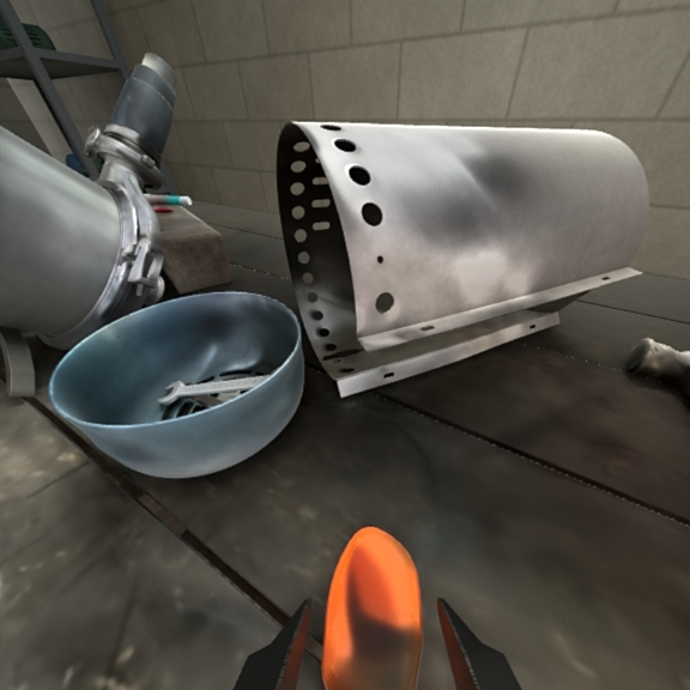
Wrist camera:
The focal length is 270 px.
<question>What forward advance puts the fingertips level with the blue grey bowl at column 91, row 395 in inches?</question>
<answer>1.9</answer>
<question>The blue grey bowl at column 91, row 395, left or right of the fingertips, and how much in inches? Positive means right.</question>
<answer>-7.1</answer>
<question>Determine the displacement, expressed in the gripper frame, that brings the fingertips to the silver combination wrench at column 175, row 394. Measure in inches. Use signs: + is right and down and forward.</question>
<answer>[-6.0, -3.5, +3.5]</answer>
<question>left or right for the grey perforated metal cover at column 439, row 247</question>
<answer>right</answer>
<question>What offset, measured in the gripper's frame, separates the fingertips from pixel column 477, row 238 in inches? Positive means right and down and forward.</question>
<answer>[+2.5, -7.2, +1.3]</answer>
